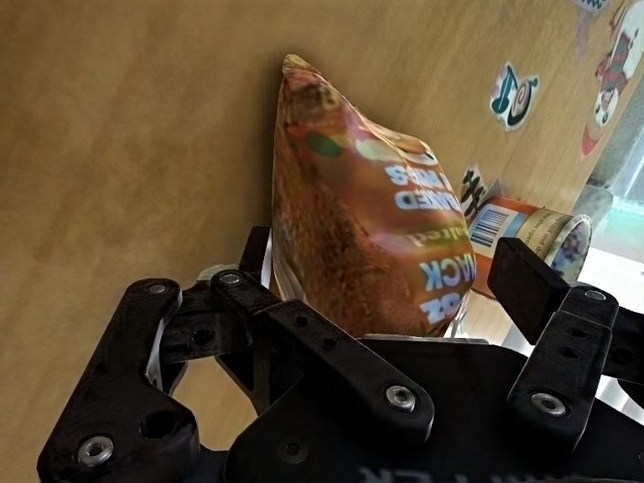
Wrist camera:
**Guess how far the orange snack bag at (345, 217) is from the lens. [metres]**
Maybe 0.139 meters.

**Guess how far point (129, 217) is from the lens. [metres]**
Maybe 0.141 meters.

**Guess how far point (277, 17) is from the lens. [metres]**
Maybe 0.154 meters.

